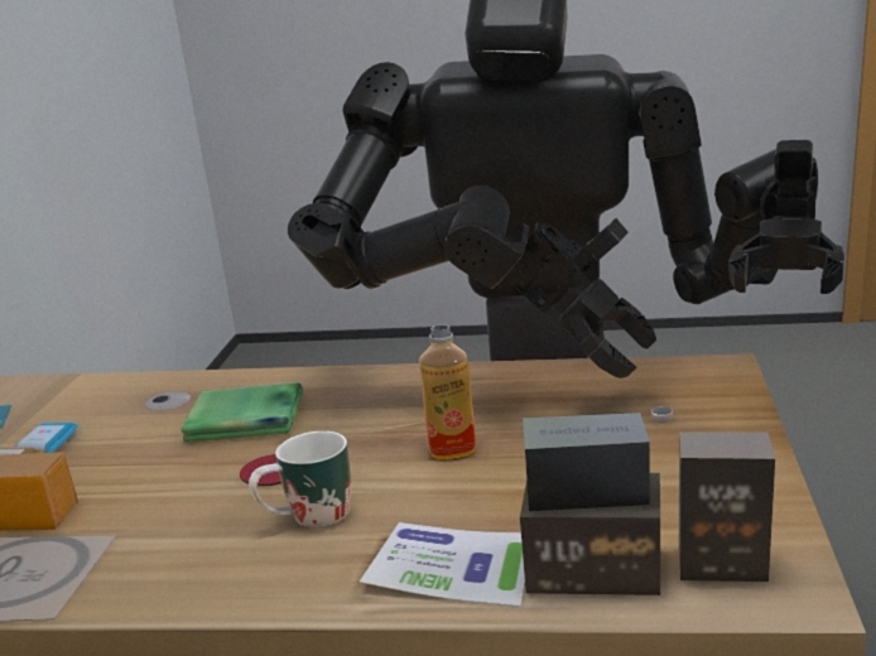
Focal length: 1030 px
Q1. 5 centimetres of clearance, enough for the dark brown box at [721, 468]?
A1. Nope.

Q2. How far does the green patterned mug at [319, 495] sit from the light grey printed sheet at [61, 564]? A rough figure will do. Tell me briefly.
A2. About 33 centimetres apart.

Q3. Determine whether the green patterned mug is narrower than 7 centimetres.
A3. Nope.

